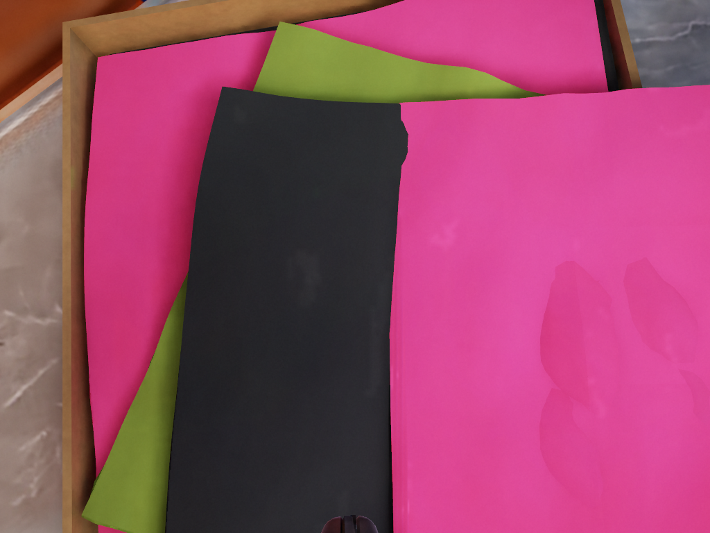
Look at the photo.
Out of pixel (509,268) and pixel (557,79), the one further from the camera is pixel (557,79).
Out of pixel (331,141) and pixel (40,224), the one further from the camera is pixel (40,224).
Out of pixel (145,409) and pixel (662,433), the one further from the camera is pixel (145,409).
The z-distance from the camera to pixel (385,237) is 189 mm.
Taking depth into account, pixel (40,224) and pixel (331,141) are 160 mm apart.
A straight line from pixel (385,237) to pixel (662,433) would be 91 mm long.
